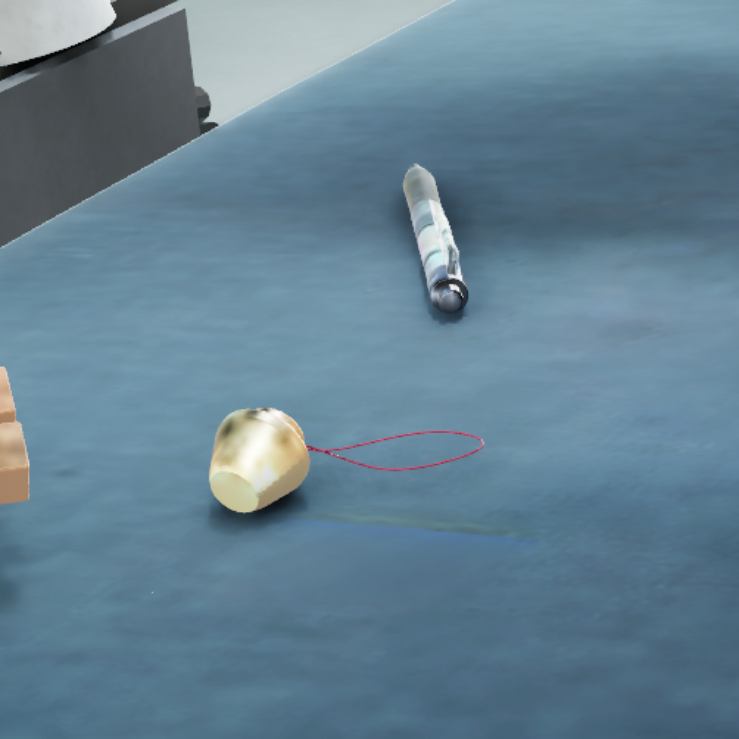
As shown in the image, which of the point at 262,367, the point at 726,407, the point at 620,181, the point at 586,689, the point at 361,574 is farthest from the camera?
the point at 620,181

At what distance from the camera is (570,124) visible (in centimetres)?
125.8

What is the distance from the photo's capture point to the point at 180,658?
2.813ft

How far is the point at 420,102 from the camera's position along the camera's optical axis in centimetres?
130.5

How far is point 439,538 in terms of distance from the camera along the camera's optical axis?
91.2 cm

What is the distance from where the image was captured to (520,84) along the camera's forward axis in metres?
1.314

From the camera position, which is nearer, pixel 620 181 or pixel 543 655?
pixel 543 655

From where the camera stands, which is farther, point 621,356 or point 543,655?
point 621,356

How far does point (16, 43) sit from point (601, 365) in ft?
1.451

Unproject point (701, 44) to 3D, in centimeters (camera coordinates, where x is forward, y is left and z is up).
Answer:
(134.2, -11.3, 11.0)

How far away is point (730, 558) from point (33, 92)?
0.578 meters

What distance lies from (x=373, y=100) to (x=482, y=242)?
0.600 feet

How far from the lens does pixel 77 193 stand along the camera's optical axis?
143.3 centimetres

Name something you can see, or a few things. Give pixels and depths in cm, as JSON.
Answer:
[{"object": "small golden bell", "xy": [259, 476], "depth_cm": 93.2}]

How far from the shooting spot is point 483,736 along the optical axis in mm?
800

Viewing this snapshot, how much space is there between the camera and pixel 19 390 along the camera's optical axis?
41.37 inches

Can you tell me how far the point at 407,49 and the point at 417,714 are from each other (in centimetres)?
59.3

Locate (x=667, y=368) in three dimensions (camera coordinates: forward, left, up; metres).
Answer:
(1.014, -0.077, 0.000)
